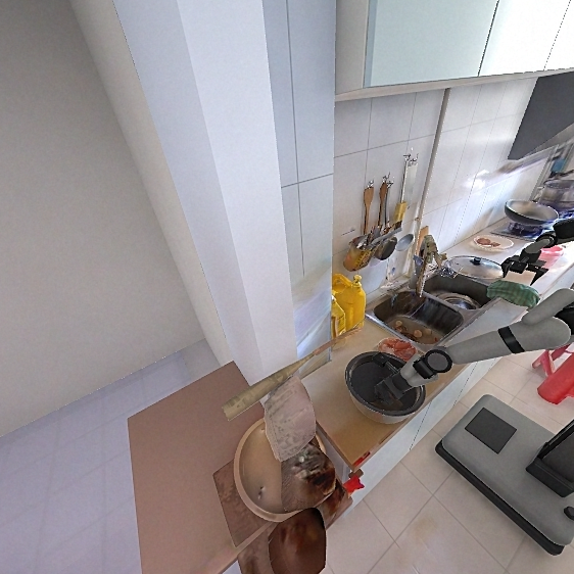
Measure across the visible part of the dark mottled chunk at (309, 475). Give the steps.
Real size ≈ 17.7 cm
Edges: (280, 497), (331, 460)
Size in pixels = √((331 - 280)² + (497 - 460)²) = 63 px
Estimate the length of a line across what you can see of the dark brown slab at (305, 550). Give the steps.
Real size ≈ 14.8 cm
Edges: (270, 562), (326, 543)
Size in pixels = √((326 - 270)² + (562 - 543)²) = 59 px
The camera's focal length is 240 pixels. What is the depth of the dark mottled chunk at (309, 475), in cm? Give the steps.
Depth = focal length × real size / size in pixels = 240 × 17.7 / 63 = 67.4 cm
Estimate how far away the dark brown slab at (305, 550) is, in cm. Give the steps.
Depth = focal length × real size / size in pixels = 240 × 14.8 / 59 = 60.2 cm
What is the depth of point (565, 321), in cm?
50.8
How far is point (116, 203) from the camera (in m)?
1.55
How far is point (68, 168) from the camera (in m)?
1.37
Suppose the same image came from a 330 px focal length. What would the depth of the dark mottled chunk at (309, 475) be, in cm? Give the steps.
Depth = focal length × real size / size in pixels = 330 × 17.7 / 63 = 92.7 cm
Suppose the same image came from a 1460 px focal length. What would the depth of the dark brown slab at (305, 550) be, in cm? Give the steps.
Depth = focal length × real size / size in pixels = 1460 × 14.8 / 59 = 366.2 cm
